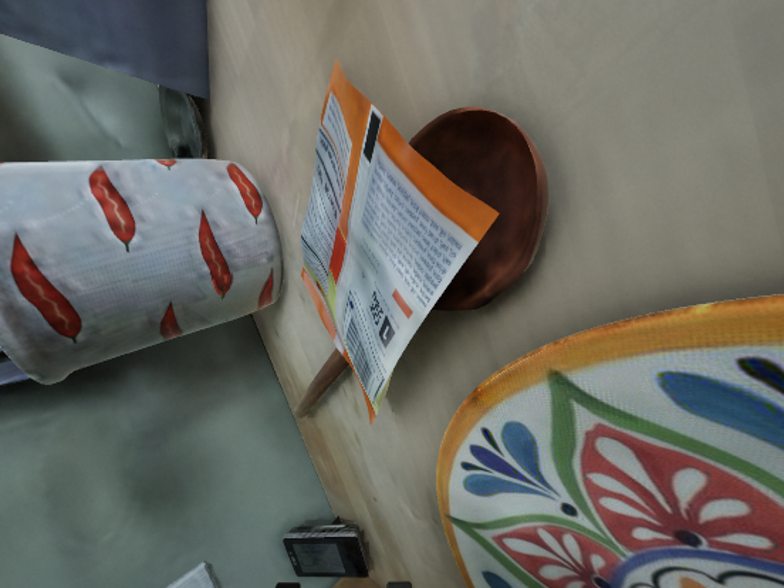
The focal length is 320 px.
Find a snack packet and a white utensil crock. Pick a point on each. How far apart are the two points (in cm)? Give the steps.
Snack packet: pixel (394, 233), depth ≈ 10.7 cm
White utensil crock: pixel (193, 253), depth ≈ 21.5 cm
Offset across the image ≈ 12.6 cm
Depth offset = 21.5 - 10.7 = 10.8 cm
Total distance = √(offset across the image² + depth offset²) = √(12.6² + 10.8²) = 16.6 cm
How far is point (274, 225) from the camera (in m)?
0.251
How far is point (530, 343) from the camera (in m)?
0.130
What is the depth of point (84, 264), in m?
0.181
